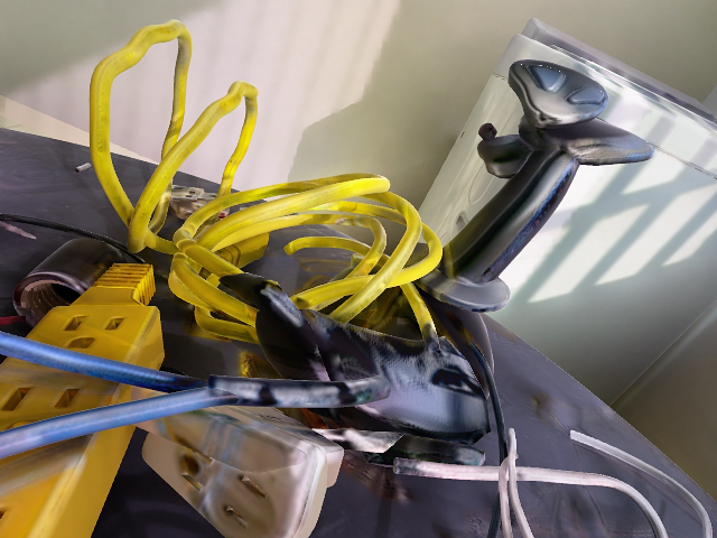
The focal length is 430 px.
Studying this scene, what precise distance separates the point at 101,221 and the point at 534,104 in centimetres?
29.7

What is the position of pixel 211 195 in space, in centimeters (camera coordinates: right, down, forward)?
(-12.3, -6.2, 35.9)

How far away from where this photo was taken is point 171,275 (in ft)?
0.744

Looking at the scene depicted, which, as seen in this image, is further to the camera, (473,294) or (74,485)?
(473,294)

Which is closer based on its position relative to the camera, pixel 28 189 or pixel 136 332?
pixel 136 332

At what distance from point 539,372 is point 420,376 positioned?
20.4 centimetres

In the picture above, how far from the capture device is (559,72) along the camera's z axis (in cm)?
25.2

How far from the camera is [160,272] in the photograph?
0.286 metres

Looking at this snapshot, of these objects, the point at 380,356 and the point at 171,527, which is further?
the point at 380,356

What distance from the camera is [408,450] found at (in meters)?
0.209

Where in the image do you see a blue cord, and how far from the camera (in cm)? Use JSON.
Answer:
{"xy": [273, 393], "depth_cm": 14.4}

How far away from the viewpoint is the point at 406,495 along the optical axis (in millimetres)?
220

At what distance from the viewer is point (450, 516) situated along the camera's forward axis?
22.0 centimetres

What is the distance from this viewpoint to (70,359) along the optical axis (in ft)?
0.435

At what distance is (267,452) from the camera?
0.463 feet

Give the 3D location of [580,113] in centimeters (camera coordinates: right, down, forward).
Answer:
(12.6, -8.8, 24.3)

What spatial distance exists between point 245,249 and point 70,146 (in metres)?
0.211

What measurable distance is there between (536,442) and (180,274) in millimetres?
254
